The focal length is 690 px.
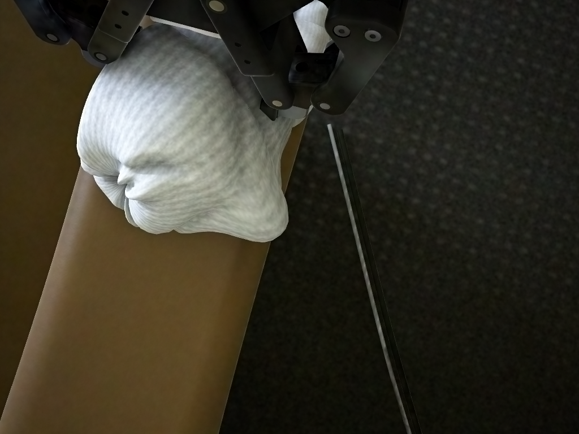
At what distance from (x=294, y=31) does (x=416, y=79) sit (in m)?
0.889

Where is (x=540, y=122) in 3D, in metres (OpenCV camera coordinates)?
(0.412, -0.154, 1.128)

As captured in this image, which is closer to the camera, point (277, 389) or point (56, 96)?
point (56, 96)

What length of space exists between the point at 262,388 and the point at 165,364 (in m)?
0.718

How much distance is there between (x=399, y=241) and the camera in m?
1.080

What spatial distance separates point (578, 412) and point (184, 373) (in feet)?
3.067

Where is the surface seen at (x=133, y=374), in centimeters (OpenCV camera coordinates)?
(-7.7, 7.8, 33.9)

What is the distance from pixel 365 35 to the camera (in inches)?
8.44

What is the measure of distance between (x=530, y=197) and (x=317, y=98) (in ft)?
3.084

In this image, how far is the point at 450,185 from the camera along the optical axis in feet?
3.605

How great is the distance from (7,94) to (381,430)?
74.6cm

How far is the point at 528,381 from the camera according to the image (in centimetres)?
108.4

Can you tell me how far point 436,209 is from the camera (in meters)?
1.092

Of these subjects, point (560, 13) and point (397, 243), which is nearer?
point (397, 243)

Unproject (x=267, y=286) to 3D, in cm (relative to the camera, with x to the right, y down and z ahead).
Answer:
(-3.4, 10.7, 104.9)

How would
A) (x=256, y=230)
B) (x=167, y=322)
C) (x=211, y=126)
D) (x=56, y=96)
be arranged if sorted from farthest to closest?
(x=56, y=96), (x=167, y=322), (x=256, y=230), (x=211, y=126)

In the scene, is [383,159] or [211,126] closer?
[211,126]

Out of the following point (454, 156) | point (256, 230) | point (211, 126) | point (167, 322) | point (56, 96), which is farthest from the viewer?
point (454, 156)

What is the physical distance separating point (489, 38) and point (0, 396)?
0.912m

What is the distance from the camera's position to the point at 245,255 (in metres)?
0.351

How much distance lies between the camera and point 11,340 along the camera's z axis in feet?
1.886

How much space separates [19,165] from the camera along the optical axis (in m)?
0.567

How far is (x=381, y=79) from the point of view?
110.2 cm
